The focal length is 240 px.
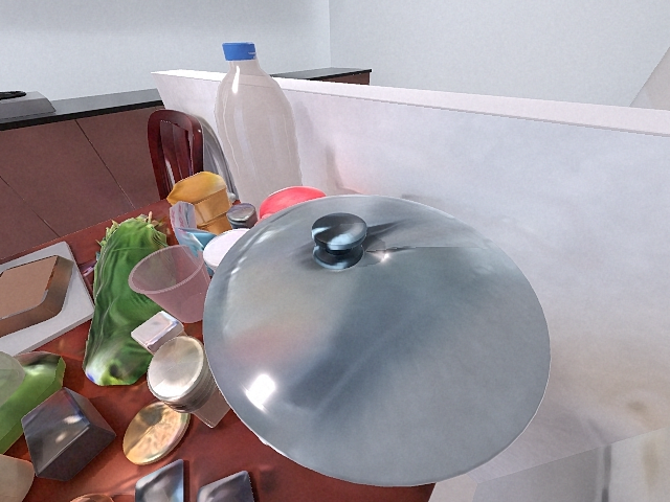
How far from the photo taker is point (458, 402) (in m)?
0.142

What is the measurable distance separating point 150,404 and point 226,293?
212 millimetres

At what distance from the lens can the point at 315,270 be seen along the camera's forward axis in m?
0.208

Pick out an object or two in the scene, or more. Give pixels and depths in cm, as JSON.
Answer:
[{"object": "brown block", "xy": [24, 288], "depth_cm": 40.3}, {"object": "large water bottle", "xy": [245, 91], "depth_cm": 36.2}, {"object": "translucent plastic cup", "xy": [190, 284], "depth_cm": 32.9}, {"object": "dark grey box", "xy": [85, 434], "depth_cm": 24.2}, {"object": "wooden chair", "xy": [181, 154], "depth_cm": 80.8}]

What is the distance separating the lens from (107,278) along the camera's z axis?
16.38 inches

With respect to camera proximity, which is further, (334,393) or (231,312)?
(231,312)

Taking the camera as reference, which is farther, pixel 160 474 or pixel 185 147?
pixel 185 147

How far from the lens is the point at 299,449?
5.17 inches

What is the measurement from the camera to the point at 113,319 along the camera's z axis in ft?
1.161

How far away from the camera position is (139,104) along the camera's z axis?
1406 mm

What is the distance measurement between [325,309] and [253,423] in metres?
0.081

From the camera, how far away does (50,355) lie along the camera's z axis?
0.317 meters

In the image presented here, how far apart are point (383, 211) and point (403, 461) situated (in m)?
0.224

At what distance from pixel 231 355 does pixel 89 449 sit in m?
0.241

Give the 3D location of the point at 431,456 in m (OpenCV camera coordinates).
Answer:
(0.051, 0.109, 0.127)

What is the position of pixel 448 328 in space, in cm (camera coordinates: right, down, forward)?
(8.0, 5.5, 16.9)

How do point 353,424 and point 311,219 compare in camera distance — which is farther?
point 311,219

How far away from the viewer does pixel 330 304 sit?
0.182 metres
